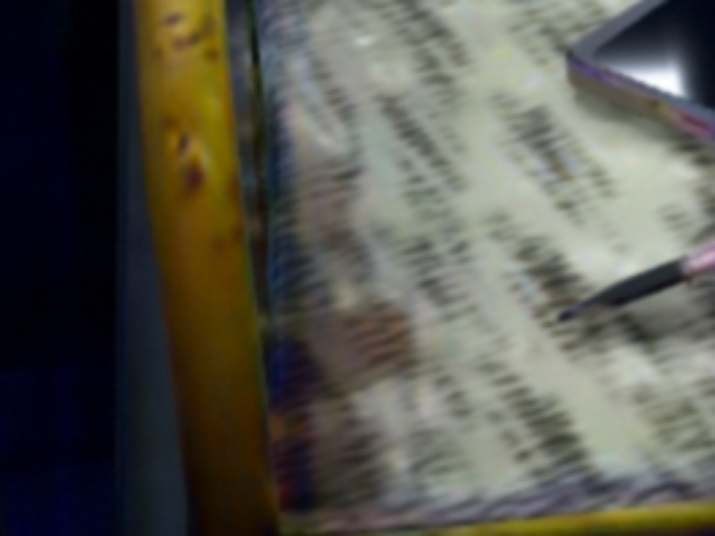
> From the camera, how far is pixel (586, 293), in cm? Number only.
111.8
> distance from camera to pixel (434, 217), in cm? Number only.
115.0
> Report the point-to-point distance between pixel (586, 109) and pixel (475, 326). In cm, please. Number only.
10.8
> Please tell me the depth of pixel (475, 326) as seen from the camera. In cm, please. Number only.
110.9
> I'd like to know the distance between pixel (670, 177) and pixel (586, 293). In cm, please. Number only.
6.0
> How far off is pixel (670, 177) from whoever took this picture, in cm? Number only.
116.1
